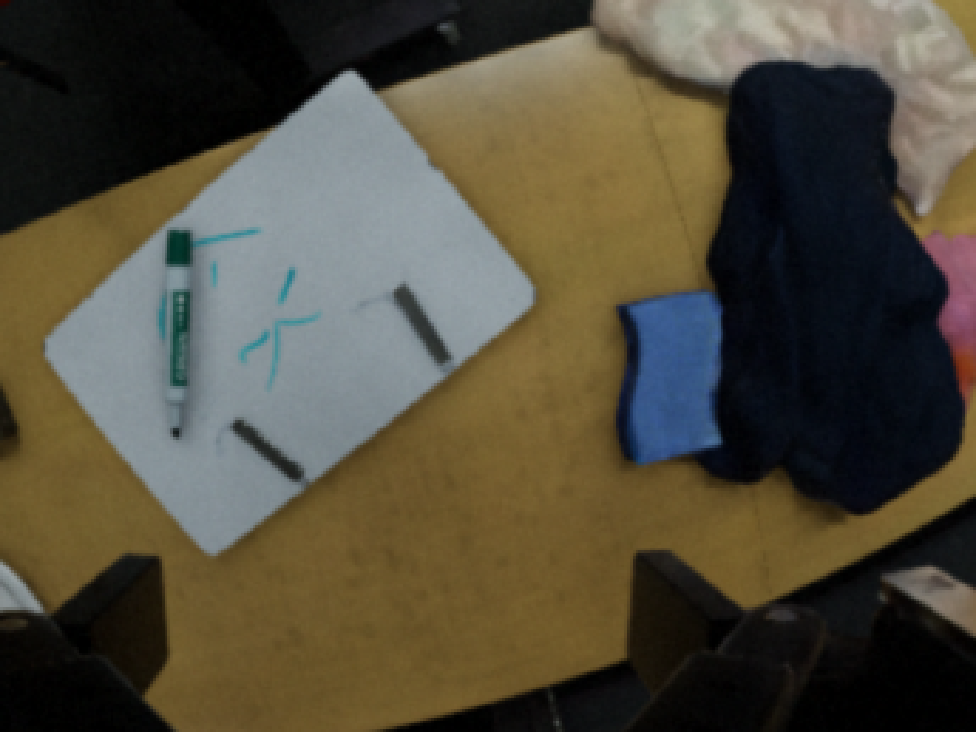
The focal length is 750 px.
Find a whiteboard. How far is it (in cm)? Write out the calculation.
Position in the image: (353, 251)
Edges: (190, 204), (378, 430)
Size in pixels = √((378 - 190)² + (430 - 204)²) = 294 px
Actual size ≈ 19.9 cm
Distance from the camera = focal length · actual size / size in pixels = 750 · 19.9 / 294 = 50.8 cm
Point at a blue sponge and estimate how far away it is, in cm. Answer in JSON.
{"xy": [679, 424], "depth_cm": 47.4}
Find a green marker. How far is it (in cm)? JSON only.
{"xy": [177, 293], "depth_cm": 48.0}
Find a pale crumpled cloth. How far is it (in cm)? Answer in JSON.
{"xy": [940, 120], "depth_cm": 43.3}
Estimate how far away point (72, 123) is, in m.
1.253
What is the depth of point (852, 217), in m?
0.420
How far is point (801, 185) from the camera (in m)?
0.419
